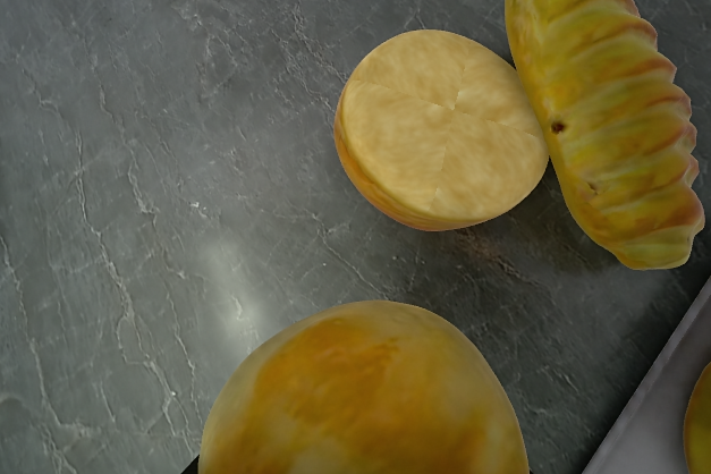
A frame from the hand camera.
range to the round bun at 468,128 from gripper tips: 12.2 cm
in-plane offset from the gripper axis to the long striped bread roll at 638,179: 10.1 cm to the right, then 6.3 cm up
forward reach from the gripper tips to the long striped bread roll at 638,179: 5.5 cm
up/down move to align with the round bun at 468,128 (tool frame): 7.9 cm up
